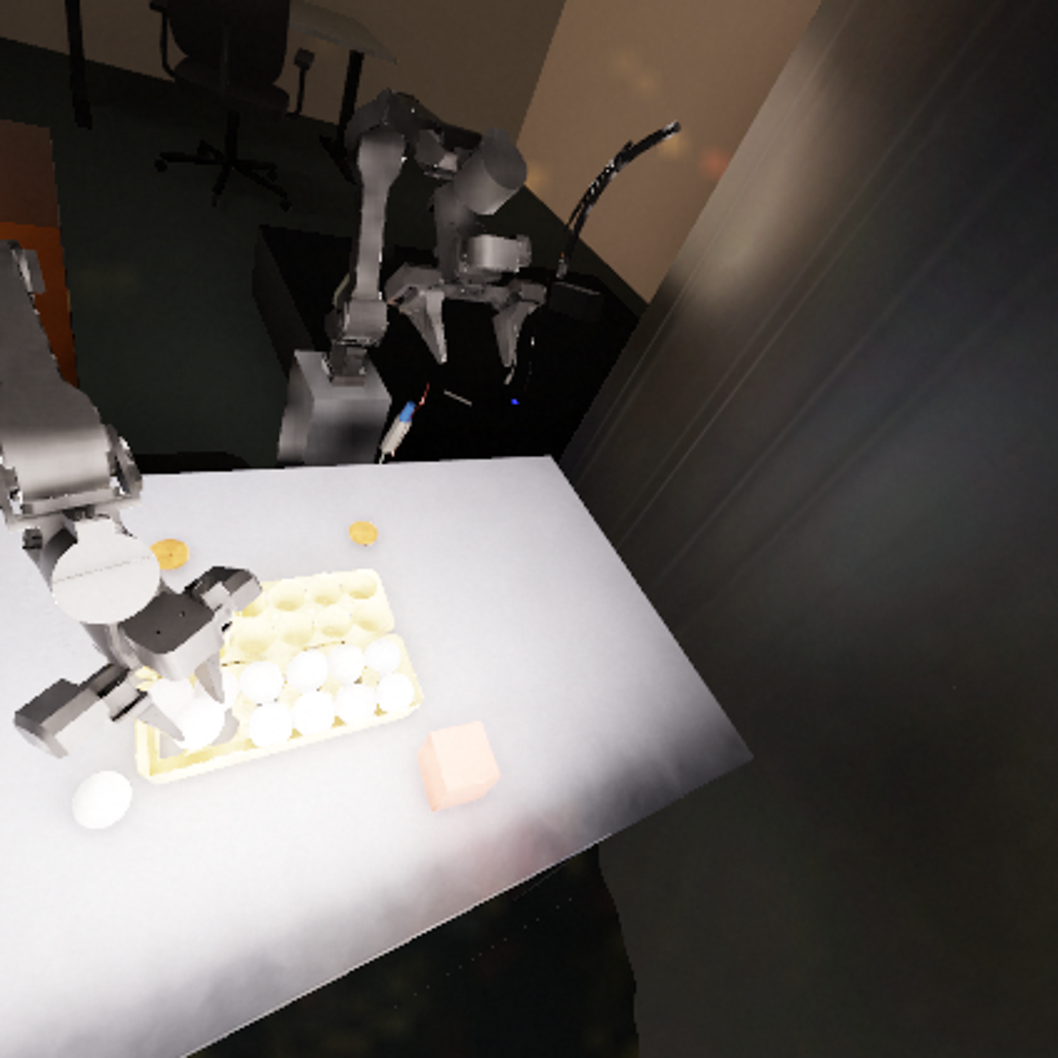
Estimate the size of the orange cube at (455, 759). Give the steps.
True span ≈ 7.3 cm
Endpoints: (447, 728), (467, 800)
Span in pixels = √((467 - 447)² + (800 - 728)²) = 75 px
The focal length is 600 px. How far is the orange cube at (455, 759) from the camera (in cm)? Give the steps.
Depth = focal length · true span / span in pixels = 600 · 7.3 / 75 = 58.4 cm
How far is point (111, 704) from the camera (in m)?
0.445
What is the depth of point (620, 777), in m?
0.722
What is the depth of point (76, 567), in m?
0.363
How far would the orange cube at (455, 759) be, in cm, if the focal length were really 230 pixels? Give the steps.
Depth = focal length · true span / span in pixels = 230 · 7.3 / 75 = 22.4 cm
